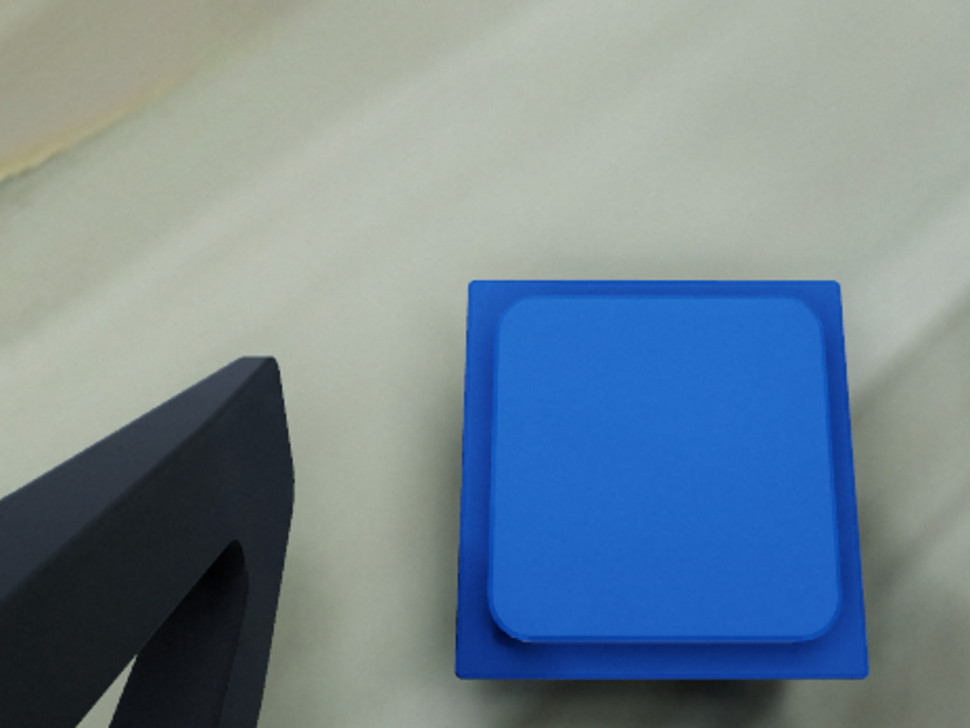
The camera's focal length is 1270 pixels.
<question>What's the depth to the blue square brick at column 703, row 402? Measure in cm. Roughly is fine. Spell it out.</question>
<answer>ten centimetres</answer>
<question>How wide is the blue square brick at column 703, row 402, so I know how far to open the claw? Measure in cm. Roughly is fine. Spell it out.</question>
<answer>three centimetres</answer>
